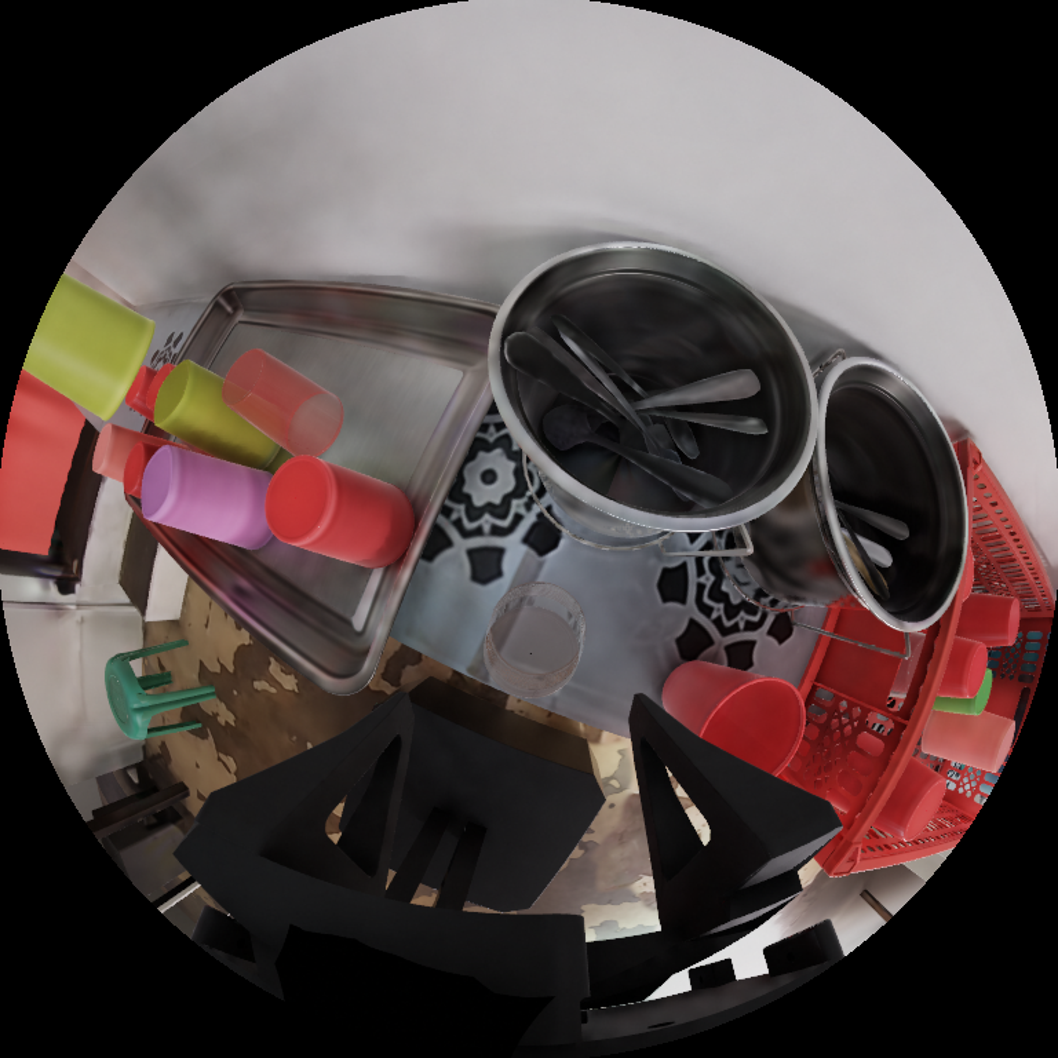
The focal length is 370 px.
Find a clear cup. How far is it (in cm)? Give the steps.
Location: (526, 642)
Edges: (487, 624), (581, 655)
Span in the image = √((581 - 487)² + (655 - 624)²) = 99 px
Actual span ≈ 5.3 cm
Distance = focal length × actual span / span in the image = 370 × 5.3 / 99 = 19.8 cm
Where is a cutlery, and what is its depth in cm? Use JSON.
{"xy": [721, 386], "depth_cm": 18.6}
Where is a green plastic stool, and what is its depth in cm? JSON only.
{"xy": [157, 706], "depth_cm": 74.1}
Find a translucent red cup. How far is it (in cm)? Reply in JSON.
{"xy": [277, 413], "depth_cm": 22.9}
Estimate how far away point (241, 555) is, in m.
0.29
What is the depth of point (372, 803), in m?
0.08
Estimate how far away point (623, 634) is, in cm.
26.6
